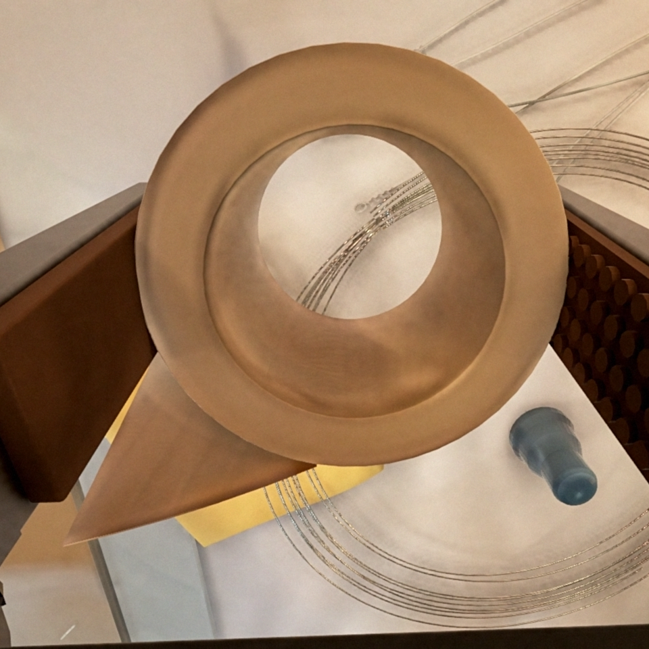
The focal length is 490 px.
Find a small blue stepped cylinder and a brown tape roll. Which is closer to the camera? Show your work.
Small blue stepped cylinder: at (547, 422), depth ≈ 19.3 cm
Brown tape roll: at (478, 306), depth ≈ 8.3 cm
Compare the depths: 8.3 < 19.3
Answer: brown tape roll
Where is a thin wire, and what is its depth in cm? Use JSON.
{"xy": [625, 78], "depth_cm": 15.5}
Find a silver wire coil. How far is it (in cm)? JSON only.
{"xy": [586, 591], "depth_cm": 23.3}
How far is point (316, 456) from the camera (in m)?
0.081
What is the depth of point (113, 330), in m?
0.062
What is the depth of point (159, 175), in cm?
6.5
